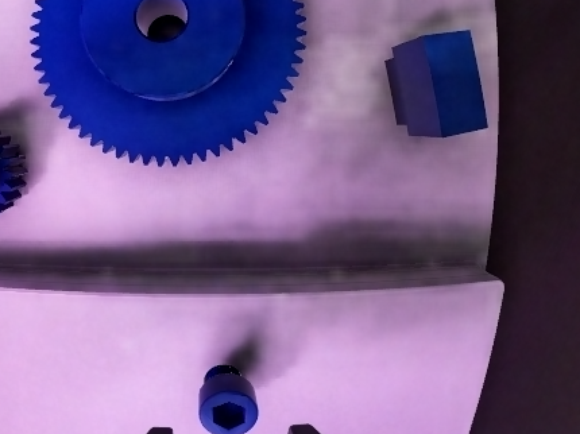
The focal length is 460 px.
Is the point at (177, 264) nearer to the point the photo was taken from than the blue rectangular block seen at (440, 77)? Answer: no
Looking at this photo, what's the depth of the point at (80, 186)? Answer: approx. 10.4 cm
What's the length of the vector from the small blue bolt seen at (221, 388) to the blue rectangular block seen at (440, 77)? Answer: approx. 7.8 cm
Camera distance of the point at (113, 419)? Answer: approx. 10.3 cm
